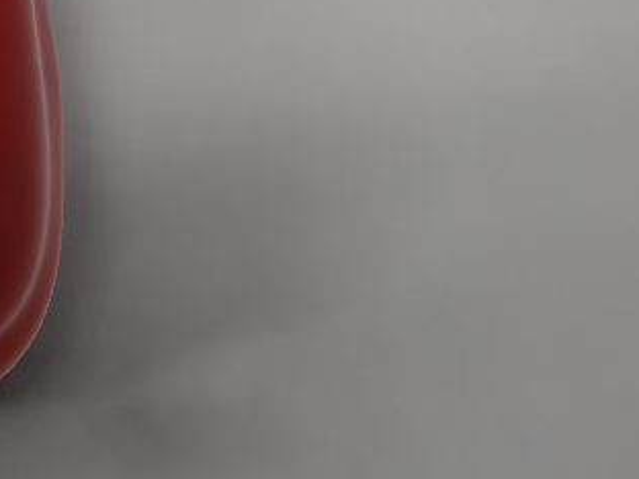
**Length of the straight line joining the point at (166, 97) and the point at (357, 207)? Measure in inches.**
1.3 inches

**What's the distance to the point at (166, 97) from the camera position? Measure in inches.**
9.4 inches

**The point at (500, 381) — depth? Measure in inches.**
8.7 inches

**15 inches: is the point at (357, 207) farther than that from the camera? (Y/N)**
N

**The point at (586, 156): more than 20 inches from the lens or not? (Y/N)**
N

